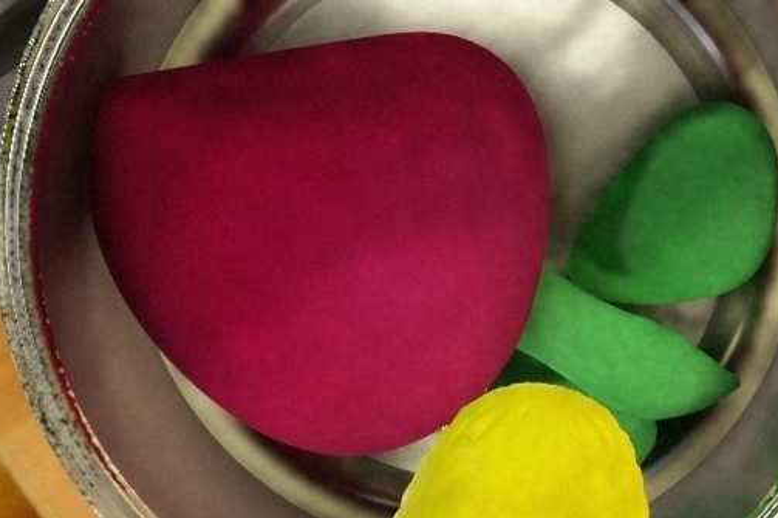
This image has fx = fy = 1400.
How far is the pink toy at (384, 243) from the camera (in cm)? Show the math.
Real span ≈ 10.9 cm
Edges: (96, 234), (765, 255)
Span in the image = √((765 - 96)² + (255 - 234)²) = 669 px
Depth = focal length × real span / span in the image = 1400 × 10.9 / 669 = 22.8 cm
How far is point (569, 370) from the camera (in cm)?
23.5
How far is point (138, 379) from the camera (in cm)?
23.3
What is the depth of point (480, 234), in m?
0.219
